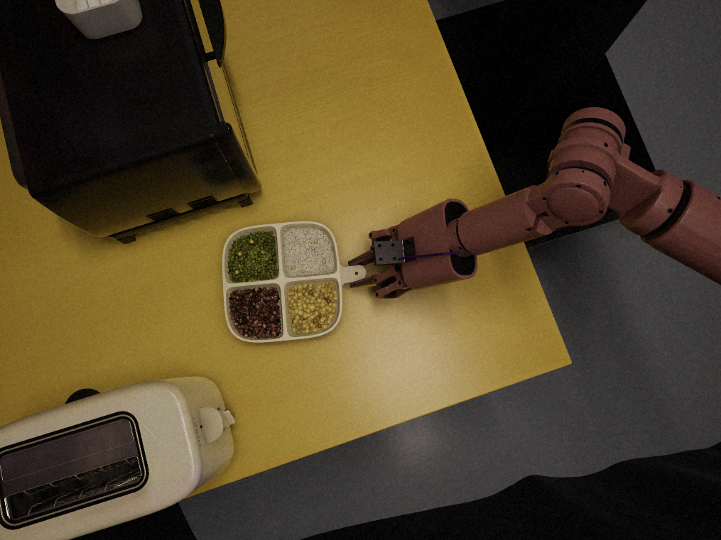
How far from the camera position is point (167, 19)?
604mm

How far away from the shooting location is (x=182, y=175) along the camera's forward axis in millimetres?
623

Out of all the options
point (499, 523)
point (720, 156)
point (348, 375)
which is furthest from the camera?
point (720, 156)

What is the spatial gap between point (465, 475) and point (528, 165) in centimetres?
81.1

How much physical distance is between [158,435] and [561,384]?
117.9 centimetres

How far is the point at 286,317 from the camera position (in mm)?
732

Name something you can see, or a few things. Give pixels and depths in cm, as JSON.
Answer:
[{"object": "white divided snack tray", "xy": [342, 272], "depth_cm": 74.0}, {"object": "cream toaster", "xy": [177, 435], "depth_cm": 56.7}]

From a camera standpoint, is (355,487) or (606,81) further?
(355,487)

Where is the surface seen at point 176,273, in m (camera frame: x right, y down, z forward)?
(-0.261, 0.005, 0.762)

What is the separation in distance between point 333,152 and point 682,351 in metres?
1.211

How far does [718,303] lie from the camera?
4.912 ft

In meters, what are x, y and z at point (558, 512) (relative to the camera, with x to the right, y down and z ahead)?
(0.427, 0.524, 1.163)

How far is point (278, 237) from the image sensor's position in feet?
2.461

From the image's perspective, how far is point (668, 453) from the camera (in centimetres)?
142.8

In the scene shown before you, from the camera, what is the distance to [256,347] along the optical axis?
0.744 m

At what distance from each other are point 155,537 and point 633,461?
1188mm

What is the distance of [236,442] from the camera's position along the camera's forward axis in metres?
0.723

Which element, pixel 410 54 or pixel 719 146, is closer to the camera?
pixel 410 54
